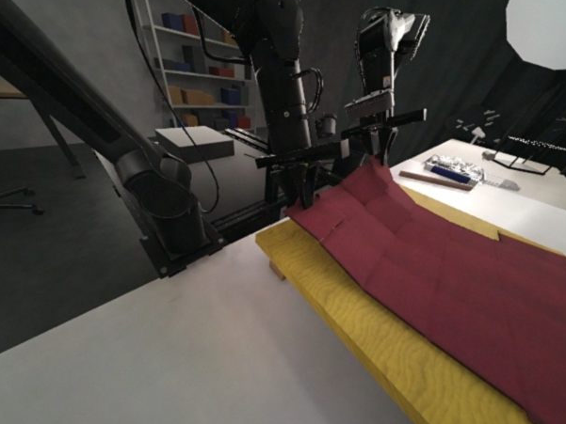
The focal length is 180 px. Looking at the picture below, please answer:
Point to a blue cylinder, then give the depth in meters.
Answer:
(468, 180), 0.805 meters

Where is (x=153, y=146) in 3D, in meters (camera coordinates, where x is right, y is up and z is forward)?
(-0.182, 0.092, 0.253)

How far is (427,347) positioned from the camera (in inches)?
7.28

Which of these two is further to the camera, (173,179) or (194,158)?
(194,158)

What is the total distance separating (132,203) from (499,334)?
2.272ft

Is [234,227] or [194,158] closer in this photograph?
[234,227]

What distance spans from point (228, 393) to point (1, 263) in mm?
1790

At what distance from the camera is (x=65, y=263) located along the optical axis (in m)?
1.079

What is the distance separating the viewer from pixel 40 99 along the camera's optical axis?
171 millimetres

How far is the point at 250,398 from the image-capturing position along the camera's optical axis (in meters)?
0.197

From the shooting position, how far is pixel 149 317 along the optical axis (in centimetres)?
25.1

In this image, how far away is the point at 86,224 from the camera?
1.347 m

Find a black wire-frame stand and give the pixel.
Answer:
(514, 164)

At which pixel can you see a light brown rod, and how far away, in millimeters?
[406, 175], 796 millimeters

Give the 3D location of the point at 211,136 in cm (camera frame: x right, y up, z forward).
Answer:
(-31.4, 32.8, 78.8)

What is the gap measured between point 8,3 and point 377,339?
456mm

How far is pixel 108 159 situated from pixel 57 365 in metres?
0.247

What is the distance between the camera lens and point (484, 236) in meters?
0.355

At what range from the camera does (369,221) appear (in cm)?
32.4

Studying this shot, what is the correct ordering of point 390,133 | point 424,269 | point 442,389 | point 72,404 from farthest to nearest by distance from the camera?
point 390,133, point 424,269, point 72,404, point 442,389
